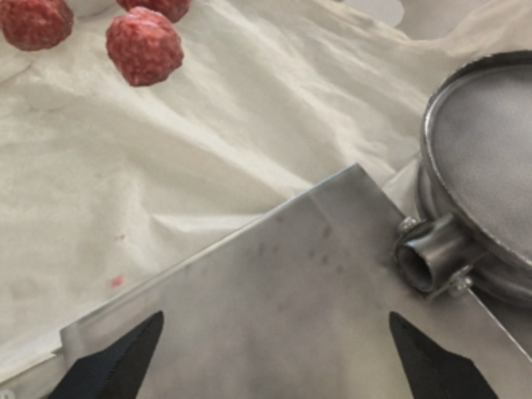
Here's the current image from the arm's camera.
1. What's the actual width across the red meat portion at (136, 35)?
A: 7 cm
B: 11 cm
A
2. What distance separates the red meat portion at (136, 35) from the camera?
A: 10 cm
B: 31 cm
C: 15 cm
D: 21 cm
B
